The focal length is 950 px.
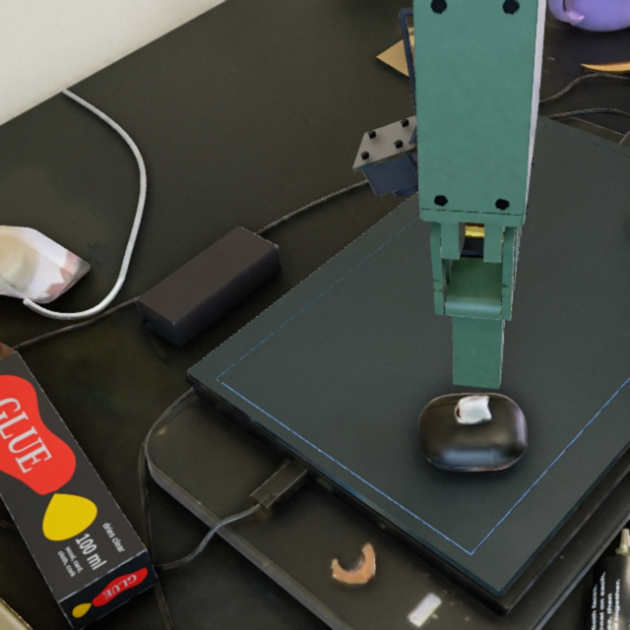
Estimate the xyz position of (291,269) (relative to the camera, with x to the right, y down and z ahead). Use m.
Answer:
(-0.018, -0.035, 0.727)

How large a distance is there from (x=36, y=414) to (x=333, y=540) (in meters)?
0.208

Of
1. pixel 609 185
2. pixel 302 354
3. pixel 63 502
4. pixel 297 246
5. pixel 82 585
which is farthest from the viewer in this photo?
pixel 297 246

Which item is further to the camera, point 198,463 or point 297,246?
point 297,246

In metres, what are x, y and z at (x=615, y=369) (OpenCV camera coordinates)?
(0.177, 0.032, 0.559)

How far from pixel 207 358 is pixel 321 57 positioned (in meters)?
0.465

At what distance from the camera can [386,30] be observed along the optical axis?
0.988 metres

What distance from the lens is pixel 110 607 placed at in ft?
1.710

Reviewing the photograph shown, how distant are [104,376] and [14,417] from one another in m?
0.082

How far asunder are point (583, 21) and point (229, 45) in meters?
0.358

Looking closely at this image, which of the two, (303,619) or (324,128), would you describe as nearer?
(303,619)

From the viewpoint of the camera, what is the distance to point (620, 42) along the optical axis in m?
0.921

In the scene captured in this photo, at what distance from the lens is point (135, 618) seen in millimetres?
526

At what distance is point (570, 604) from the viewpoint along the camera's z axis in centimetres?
50.6

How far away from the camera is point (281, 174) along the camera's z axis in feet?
2.686

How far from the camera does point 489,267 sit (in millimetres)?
427

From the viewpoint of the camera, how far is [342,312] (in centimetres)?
61.9
